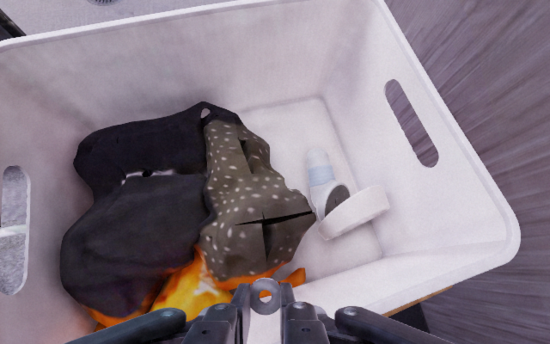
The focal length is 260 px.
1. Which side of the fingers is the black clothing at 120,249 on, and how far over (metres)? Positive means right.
-0.14
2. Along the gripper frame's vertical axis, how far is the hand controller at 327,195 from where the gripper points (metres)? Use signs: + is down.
-0.07
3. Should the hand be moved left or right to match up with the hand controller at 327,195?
right
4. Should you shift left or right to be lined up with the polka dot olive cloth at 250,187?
left
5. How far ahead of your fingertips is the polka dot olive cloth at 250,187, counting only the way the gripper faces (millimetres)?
108
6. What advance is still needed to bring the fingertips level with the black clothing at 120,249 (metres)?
0.09
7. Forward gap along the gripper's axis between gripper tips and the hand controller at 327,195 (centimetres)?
17
